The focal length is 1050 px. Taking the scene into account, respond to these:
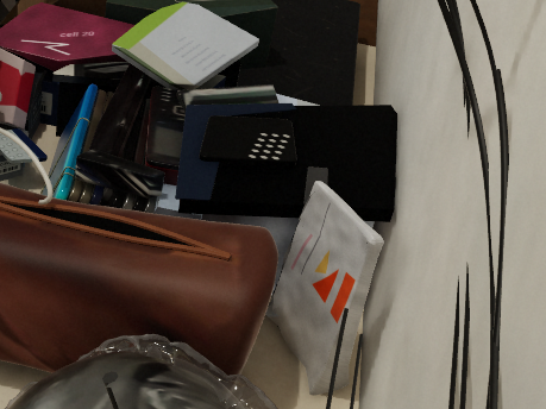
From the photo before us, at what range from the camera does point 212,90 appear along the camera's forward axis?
3.139 feet

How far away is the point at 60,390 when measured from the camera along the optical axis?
647 mm

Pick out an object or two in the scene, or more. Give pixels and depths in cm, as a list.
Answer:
- white green packaging (193, 54): 97.2 cm
- black glossy casing (137, 180): 85.8 cm
- bright blue slab (75, 129): 94.1 cm
- thin black slab (236, 144): 87.5 cm

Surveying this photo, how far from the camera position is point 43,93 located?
1.03 metres

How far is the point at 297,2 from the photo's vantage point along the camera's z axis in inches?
48.44

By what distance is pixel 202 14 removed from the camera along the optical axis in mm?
989

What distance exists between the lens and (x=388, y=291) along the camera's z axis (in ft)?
2.68

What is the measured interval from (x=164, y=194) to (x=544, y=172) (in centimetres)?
46.9

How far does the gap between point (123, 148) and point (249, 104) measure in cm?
11.8

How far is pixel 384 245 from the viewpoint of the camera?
0.89 metres

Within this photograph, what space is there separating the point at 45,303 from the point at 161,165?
0.17 m

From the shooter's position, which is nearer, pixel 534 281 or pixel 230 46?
pixel 534 281

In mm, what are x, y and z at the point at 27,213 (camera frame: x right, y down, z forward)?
(-180, 7, 780)

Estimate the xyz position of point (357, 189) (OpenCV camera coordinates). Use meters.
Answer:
(0.070, -0.012, 0.868)

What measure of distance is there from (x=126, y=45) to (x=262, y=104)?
0.14 m

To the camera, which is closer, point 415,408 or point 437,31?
point 415,408

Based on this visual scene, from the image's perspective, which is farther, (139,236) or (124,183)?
(124,183)

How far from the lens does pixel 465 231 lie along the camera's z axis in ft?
1.93
